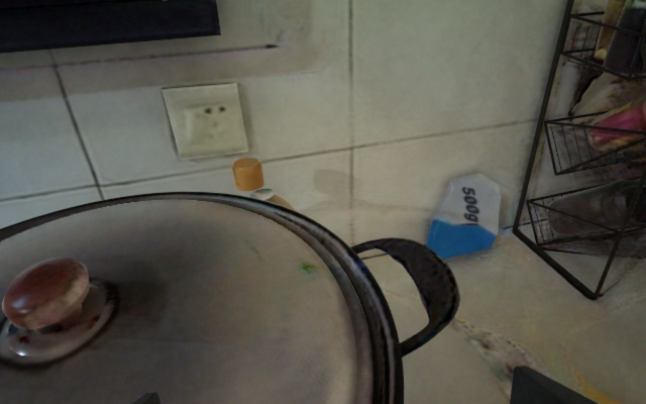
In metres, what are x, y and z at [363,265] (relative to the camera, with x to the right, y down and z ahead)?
(0.029, 0.045, 0.295)

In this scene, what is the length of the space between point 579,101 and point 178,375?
0.669 m

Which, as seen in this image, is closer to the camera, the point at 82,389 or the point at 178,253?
the point at 82,389

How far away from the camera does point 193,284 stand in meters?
0.247

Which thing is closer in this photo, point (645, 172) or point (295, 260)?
point (295, 260)

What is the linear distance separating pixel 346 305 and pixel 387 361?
4.5 centimetres

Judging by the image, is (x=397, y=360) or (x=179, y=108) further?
(x=179, y=108)

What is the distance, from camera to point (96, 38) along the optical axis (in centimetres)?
38.3

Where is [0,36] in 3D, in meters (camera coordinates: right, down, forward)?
(-0.278, -0.142, 0.360)

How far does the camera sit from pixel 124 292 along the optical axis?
0.237 m

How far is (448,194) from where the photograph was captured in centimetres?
65.6

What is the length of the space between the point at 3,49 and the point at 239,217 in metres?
0.266

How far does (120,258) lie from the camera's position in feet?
0.870

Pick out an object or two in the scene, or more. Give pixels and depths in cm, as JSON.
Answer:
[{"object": "black wire spice rack", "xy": [596, 68], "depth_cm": 55.2}, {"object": "wall socket", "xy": [193, 116], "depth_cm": 49.7}]

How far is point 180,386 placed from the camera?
0.195 metres

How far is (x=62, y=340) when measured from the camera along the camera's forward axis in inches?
8.19

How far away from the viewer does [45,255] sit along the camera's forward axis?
10.90 inches

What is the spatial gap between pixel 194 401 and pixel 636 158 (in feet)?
2.370
